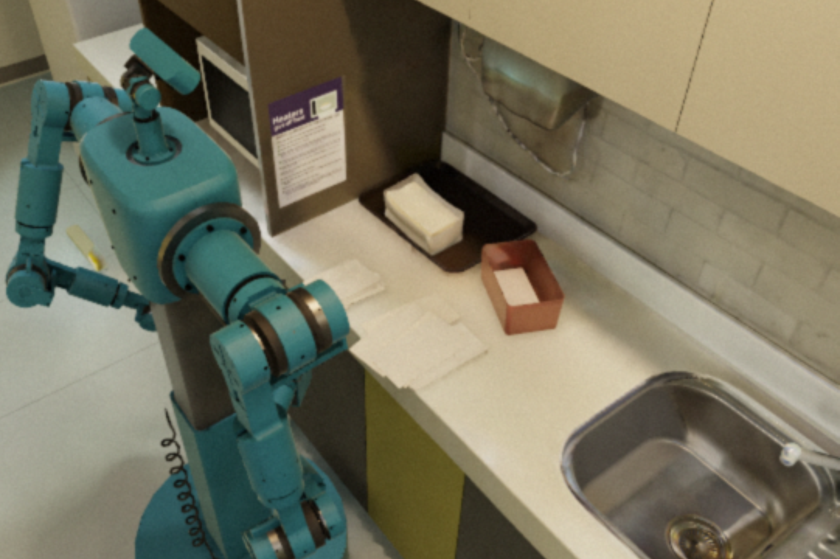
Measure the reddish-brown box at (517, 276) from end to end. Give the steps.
True size ≈ 22.9 cm
Edge pixels: (503, 242), (541, 330)
Size in the image = √((541 - 503)² + (330 - 242)²) = 96 px
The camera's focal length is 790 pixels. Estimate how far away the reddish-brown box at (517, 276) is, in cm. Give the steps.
Depth = focal length × true size / size in the image = 790 × 22.9 / 96 = 188.4 cm
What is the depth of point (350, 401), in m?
2.049
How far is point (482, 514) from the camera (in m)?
1.659
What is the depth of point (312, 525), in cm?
125.8
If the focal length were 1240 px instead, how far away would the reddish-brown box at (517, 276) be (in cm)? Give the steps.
Depth = focal length × true size / size in the image = 1240 × 22.9 / 96 = 295.8 cm
